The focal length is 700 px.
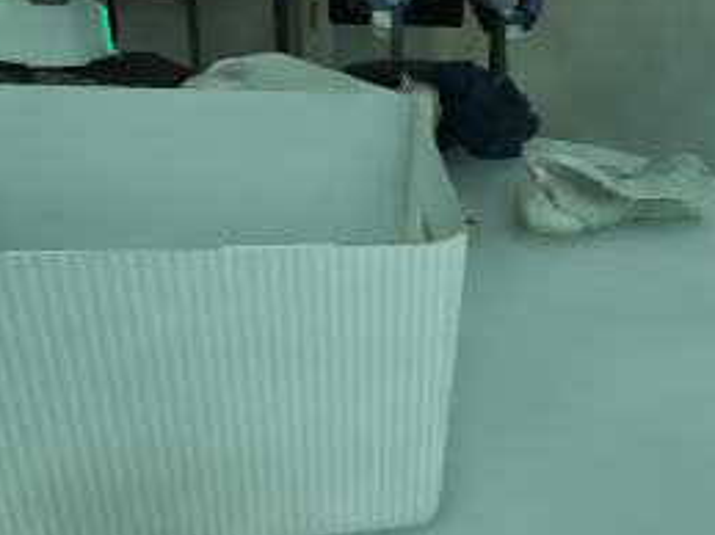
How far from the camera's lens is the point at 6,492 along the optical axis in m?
0.356

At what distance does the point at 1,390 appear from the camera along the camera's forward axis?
0.331 m

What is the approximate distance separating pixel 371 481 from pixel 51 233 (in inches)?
13.85

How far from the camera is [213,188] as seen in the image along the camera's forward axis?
58.2 cm

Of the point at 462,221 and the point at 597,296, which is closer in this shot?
the point at 462,221

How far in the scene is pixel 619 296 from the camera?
1.967ft

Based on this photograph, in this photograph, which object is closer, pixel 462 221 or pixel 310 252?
pixel 310 252

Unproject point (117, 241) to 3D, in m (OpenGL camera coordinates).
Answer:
(-0.173, 0.023, -0.599)

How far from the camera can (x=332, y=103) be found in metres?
0.555

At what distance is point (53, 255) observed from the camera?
303 millimetres

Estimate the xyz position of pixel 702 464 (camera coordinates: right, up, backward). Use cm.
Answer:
(21.0, -12.1, -40.3)

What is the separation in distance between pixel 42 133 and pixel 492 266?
0.373 m

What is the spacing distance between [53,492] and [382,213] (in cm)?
31.0

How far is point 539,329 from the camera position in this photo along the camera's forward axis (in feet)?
1.819

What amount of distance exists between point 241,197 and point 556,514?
1.115ft

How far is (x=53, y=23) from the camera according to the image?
1092 mm

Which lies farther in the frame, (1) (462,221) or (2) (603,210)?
(2) (603,210)
